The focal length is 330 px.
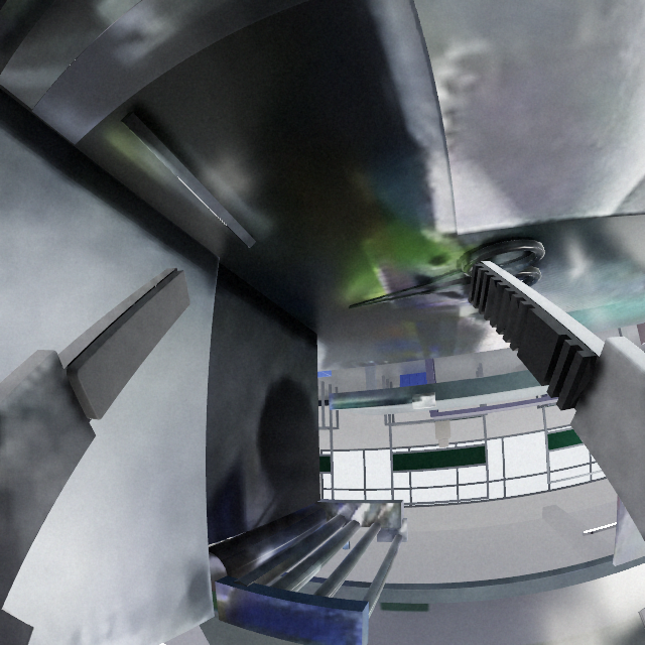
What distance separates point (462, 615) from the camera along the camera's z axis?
1.215 feet

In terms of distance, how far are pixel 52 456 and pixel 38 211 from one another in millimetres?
117

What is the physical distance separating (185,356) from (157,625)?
0.512ft

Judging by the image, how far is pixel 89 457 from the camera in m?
0.109

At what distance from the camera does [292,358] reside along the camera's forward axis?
323mm

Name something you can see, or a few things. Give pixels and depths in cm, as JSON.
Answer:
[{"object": "long grey bar", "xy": [234, 227], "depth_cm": 18.2}]

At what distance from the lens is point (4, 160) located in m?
0.079

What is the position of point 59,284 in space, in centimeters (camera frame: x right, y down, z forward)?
(-11.0, -1.6, 10.9)

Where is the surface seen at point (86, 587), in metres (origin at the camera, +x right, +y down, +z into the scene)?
(-0.100, 0.112, 0.083)

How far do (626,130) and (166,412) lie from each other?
28.1 centimetres

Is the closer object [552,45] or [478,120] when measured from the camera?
[552,45]

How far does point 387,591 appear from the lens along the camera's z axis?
0.416m

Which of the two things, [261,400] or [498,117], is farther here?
[261,400]

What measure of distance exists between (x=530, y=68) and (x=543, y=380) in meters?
0.119

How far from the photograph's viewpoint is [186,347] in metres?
0.183

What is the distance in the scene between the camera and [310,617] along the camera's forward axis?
0.134m

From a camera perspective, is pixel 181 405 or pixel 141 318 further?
pixel 181 405

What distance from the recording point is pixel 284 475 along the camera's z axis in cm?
27.0
